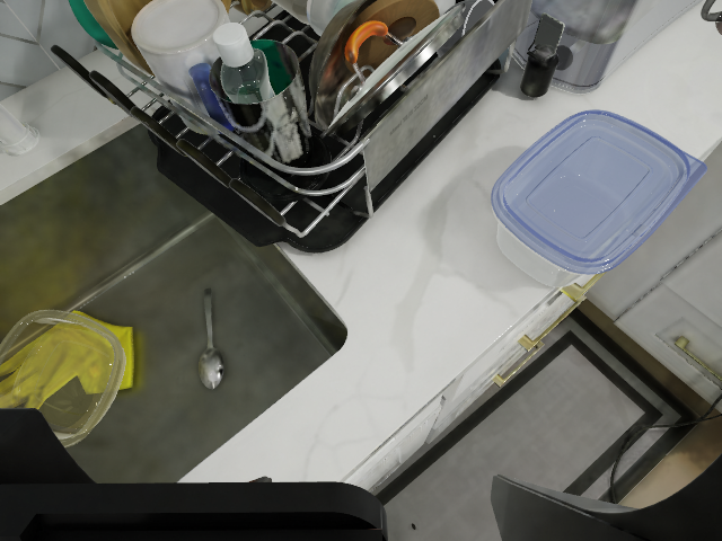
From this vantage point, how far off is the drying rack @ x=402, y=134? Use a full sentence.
From the viewpoint of this photo, the drying rack @ x=402, y=134 is 380 mm away.

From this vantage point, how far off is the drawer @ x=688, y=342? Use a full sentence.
From the viewpoint of this photo, the drawer @ x=688, y=342 is 1029 mm away.

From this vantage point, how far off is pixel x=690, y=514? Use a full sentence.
From the viewpoint of this photo, pixel x=690, y=514 is 61 mm away.

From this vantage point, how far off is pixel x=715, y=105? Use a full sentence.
From the viewpoint of this photo, pixel x=715, y=105 is 488 mm away.

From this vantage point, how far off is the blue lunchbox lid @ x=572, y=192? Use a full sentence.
From the viewpoint of this photo, the blue lunchbox lid @ x=572, y=192 is 374 mm away.

